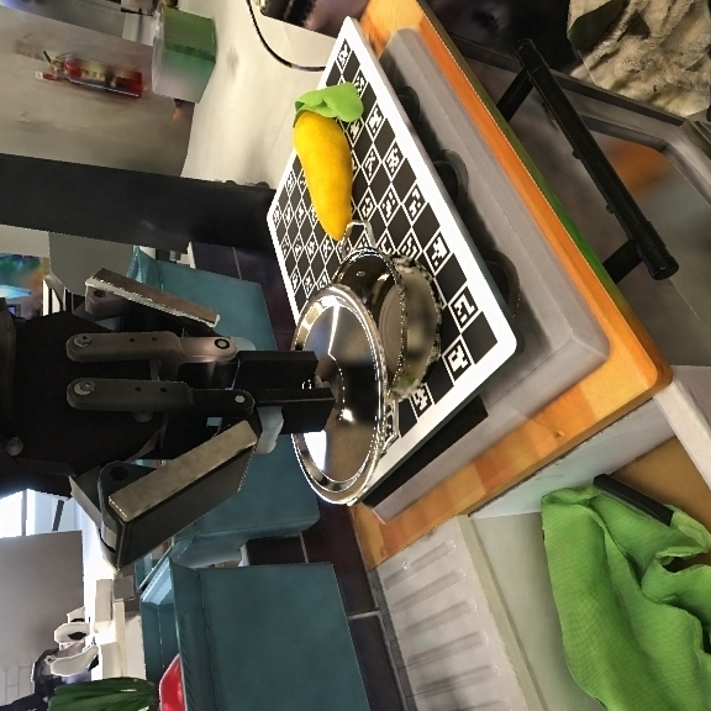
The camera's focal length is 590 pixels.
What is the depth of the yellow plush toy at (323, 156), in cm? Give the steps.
Actual size: about 9.5 cm
Endpoints: (317, 218), (331, 86)
Size in pixels = sqrt((331 - 317)^2 + (218 - 86)^2) = 133 px
Distance from the camera = focal length * actual size / size in pixels = 590 * 9.5 / 133 = 42.1 cm
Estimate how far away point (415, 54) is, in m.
0.41
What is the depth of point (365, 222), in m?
0.35
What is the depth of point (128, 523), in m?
0.18
